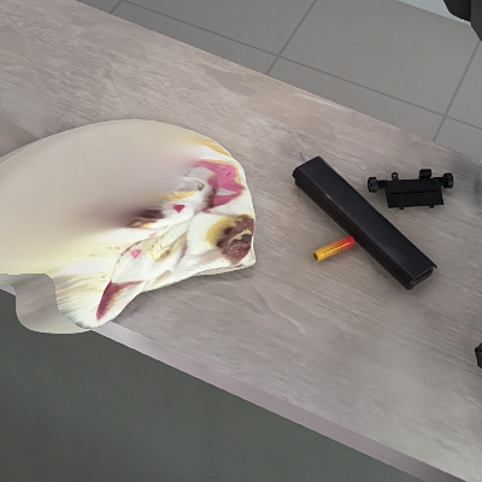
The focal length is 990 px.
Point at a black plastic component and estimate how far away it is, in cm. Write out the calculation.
Pixel: (412, 194)
Edges: (368, 190), (451, 187)
Size in pixels = sqrt((451 - 368)^2 + (190 - 187)^2) = 83 px
Physical size ≈ 8.7 cm
Distance from the camera = focal length * physical size / size in pixels = 990 * 8.7 / 83 = 103.8 cm
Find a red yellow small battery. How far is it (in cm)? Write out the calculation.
Pixel: (316, 253)
Edges: (313, 257), (354, 239)
Size in pixels = sqrt((354 - 313)^2 + (257 - 239)^2) = 45 px
Physical size ≈ 4.5 cm
Distance from the camera = focal length * physical size / size in pixels = 990 * 4.5 / 45 = 99.0 cm
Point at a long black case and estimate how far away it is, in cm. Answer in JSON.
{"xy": [389, 246], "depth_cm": 93.4}
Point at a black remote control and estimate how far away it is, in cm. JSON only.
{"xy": [317, 201], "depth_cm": 97.8}
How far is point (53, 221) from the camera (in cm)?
90.4
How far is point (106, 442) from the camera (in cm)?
132.7
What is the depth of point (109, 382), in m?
1.20
